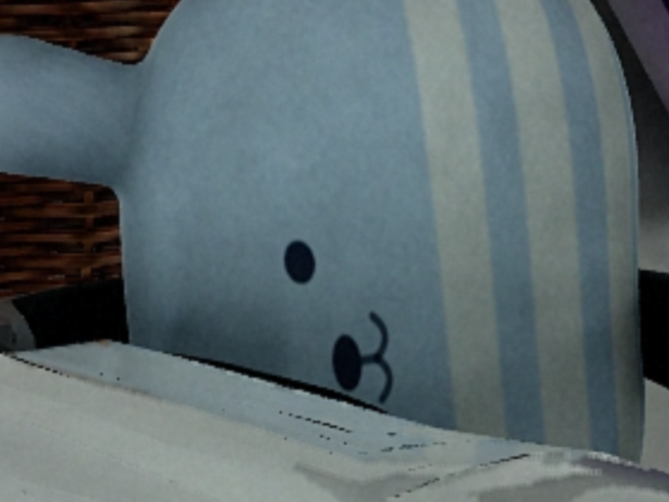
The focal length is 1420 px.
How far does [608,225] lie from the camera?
0.169 meters

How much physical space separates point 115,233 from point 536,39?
0.494 ft

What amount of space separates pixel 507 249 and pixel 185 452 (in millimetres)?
74

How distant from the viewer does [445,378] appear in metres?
0.164

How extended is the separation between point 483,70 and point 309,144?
22 mm

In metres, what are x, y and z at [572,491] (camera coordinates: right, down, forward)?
(0.014, 0.015, 0.086)

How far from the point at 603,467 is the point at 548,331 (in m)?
0.077

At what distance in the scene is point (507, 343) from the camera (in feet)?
0.541

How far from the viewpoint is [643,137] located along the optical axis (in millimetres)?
314

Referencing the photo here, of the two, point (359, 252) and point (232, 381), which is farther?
point (359, 252)

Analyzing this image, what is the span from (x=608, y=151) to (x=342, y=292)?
3.7cm

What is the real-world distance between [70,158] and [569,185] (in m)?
0.060

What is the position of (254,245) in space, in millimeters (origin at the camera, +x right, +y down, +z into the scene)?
(-9, -1, 159)

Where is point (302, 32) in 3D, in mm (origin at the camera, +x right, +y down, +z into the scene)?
(-4, -25, 159)

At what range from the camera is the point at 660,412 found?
335mm

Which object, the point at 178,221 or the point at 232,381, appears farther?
the point at 178,221

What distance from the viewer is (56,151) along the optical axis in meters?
0.170

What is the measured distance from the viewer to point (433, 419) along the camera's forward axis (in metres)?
0.165

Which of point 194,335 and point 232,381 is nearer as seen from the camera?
point 232,381

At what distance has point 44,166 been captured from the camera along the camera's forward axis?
0.564 ft

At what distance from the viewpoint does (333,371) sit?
0.161m
